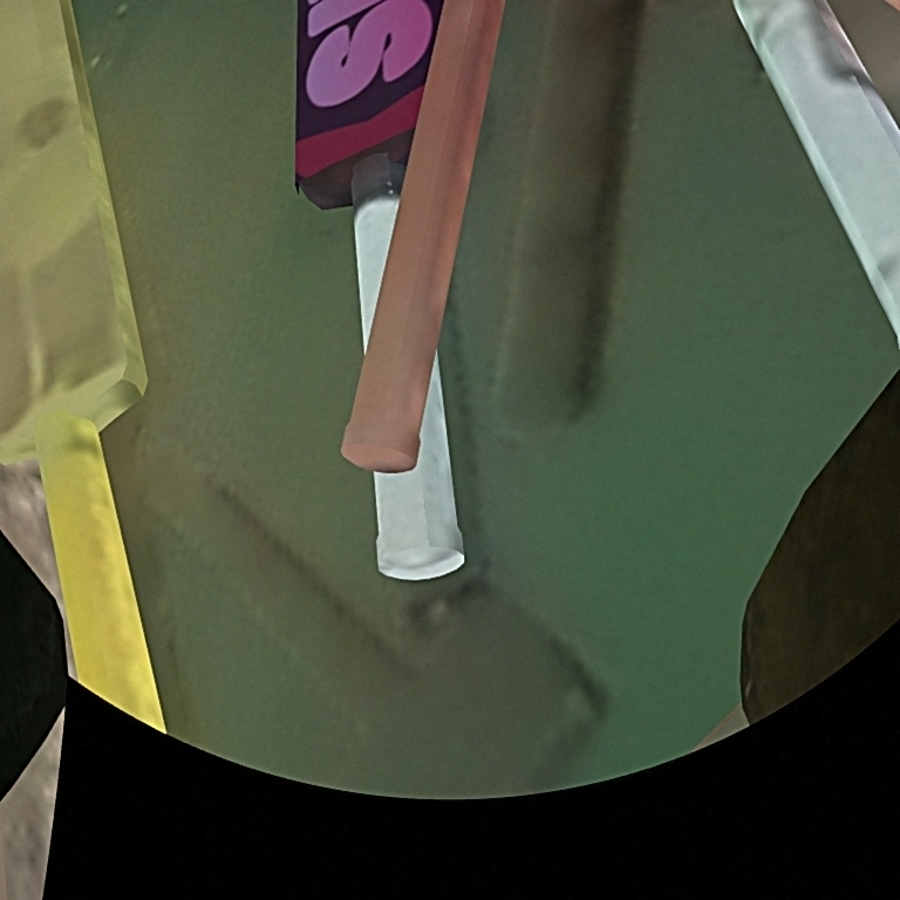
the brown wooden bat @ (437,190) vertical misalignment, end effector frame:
Up: 4.3 cm.
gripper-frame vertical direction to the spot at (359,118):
Up.
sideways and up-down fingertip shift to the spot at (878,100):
Right: 15.8 cm, up: 7.3 cm.
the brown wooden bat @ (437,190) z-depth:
42.8 cm.
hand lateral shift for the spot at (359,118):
Left: 4.0 cm.
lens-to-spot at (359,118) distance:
51.2 cm.
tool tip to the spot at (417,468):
31.4 cm.
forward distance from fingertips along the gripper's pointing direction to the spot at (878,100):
28.8 cm.
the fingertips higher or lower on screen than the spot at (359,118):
Lower.
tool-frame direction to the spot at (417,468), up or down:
Down.
